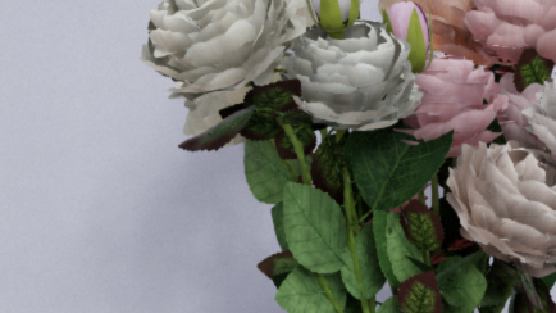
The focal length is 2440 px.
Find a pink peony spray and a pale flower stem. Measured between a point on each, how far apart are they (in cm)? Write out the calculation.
Pink peony spray: at (420, 225), depth ≈ 113.9 cm
Pale flower stem: at (525, 195), depth ≈ 110.9 cm
Offset in the image plane ≈ 5.0 cm
Depth offset = 113.9 − 110.9 = 3.0 cm
Distance = √(offset in the image plane² + depth offset²) = √(5.0² + 3.0²) = 5.8 cm
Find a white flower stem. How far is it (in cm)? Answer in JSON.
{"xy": [329, 84], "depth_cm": 109.7}
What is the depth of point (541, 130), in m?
1.11
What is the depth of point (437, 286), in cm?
113.0
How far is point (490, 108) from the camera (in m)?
1.15
